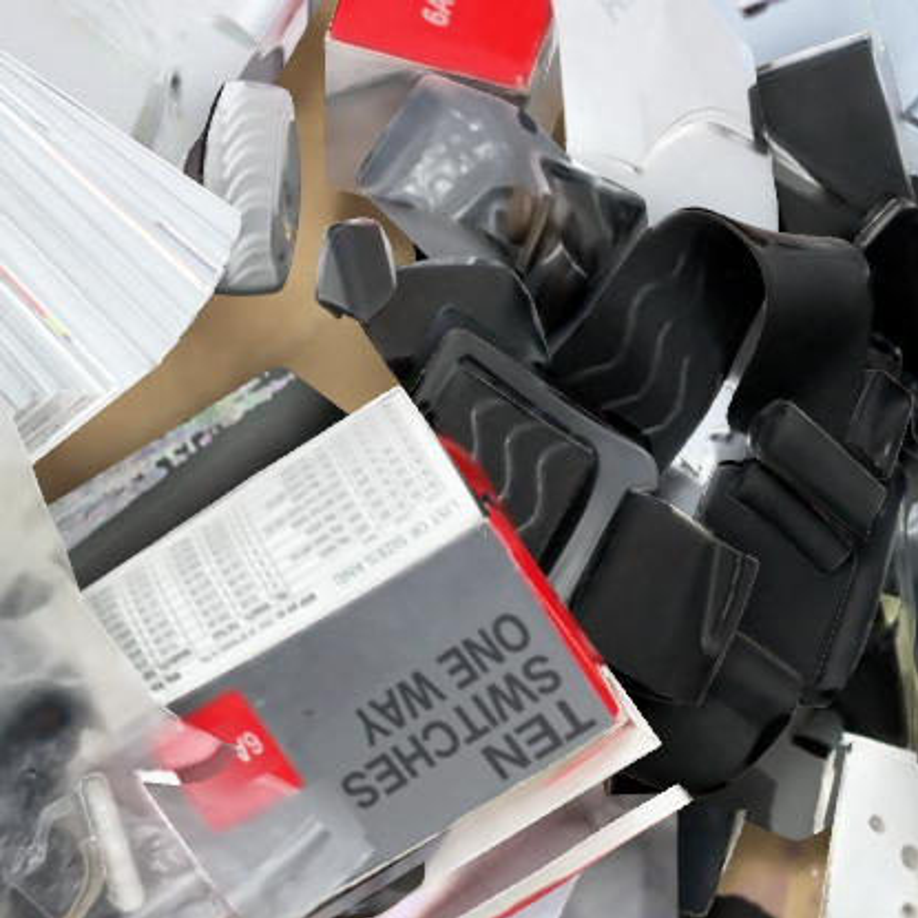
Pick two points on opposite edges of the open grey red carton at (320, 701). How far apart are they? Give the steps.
True span ≈ 10.0 cm
Opposite edges: (160, 809), (532, 559)
Span in pixels = √((532 - 160)² + (809 - 559)²) = 448 px
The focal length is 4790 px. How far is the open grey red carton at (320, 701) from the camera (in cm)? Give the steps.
Depth = focal length × true span / span in pixels = 4790 × 10.0 / 448 = 106.9 cm
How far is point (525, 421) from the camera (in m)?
1.124
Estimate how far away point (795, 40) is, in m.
1.253
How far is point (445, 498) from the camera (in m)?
1.075
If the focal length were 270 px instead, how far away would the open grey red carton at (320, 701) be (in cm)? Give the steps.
Depth = focal length × true span / span in pixels = 270 × 10.0 / 448 = 6.0 cm
